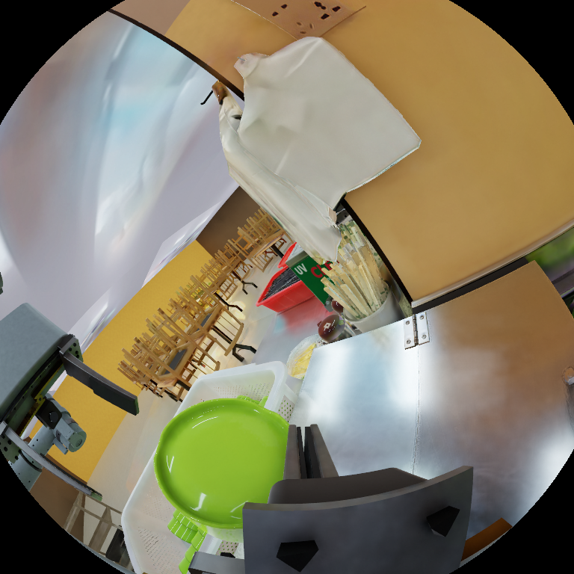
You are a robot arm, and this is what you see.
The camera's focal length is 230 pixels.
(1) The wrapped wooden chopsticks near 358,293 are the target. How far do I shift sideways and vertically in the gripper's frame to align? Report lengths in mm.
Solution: Right by 104 millimeters, up by 111 millimeters.
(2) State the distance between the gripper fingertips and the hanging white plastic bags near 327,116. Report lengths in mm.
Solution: 299 millimeters.
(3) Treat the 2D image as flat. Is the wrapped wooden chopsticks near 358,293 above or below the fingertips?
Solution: Above.
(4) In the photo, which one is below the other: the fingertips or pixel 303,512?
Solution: Pixel 303,512.
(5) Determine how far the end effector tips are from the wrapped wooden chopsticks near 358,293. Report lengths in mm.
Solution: 274 millimeters.
